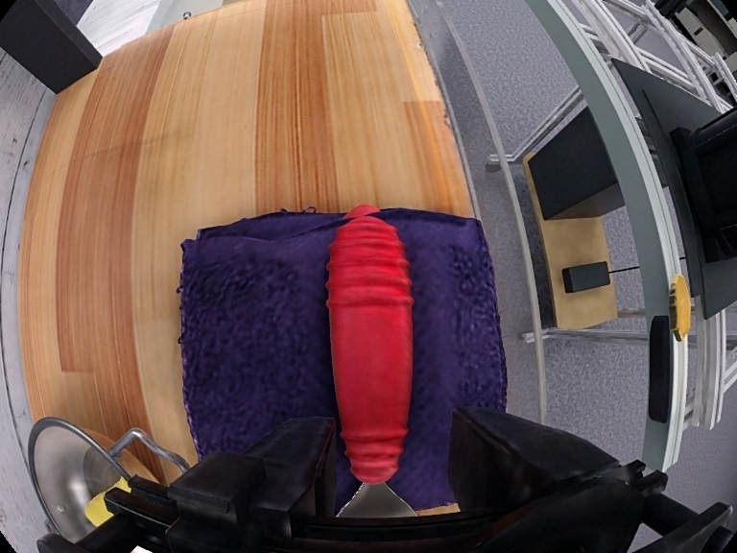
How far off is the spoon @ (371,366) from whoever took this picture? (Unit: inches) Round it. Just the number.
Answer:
3
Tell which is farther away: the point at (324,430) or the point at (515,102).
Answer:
point at (515,102)
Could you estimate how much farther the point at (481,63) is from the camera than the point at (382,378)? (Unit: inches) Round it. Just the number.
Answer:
29
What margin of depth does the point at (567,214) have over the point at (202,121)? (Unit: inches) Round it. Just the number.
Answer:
19
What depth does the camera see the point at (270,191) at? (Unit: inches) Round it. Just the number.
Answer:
4
